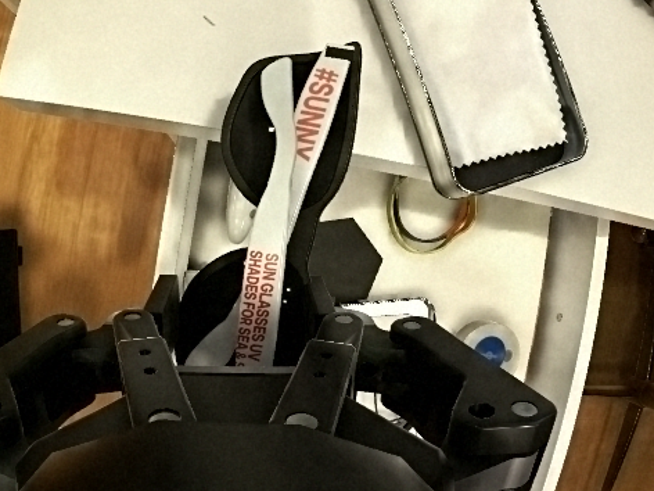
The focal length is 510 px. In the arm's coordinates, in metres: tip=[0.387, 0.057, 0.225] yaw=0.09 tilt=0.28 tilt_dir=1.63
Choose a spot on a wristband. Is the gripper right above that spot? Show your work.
Wristband: pixel (473, 204)
Spot straight below the gripper: (244, 269)
Offset right in the image ≈ 0.170 m
Offset up in the image ≈ 0.047 m
Image right, in the arm's axes = (cos(yaw), sin(yaw)) = (cos(0.09), sin(0.09)) = (0.996, 0.090)
Image up, in the arm's axes = (-sin(yaw), cos(yaw)) = (-0.090, 0.996)
Move = offset right × image right + offset up × image up = 0.170 × (0.996, 0.090) + 0.047 × (-0.090, 0.996) = (0.165, 0.062) m
New position = tip + move = (0.387, 0.057) + (0.165, 0.062) = (0.552, 0.119) m
Distance to move = √(0.165² + 0.062²) = 0.176 m
Lined up (within 0.02 m)? 0.176 ≥ 0.02, so no
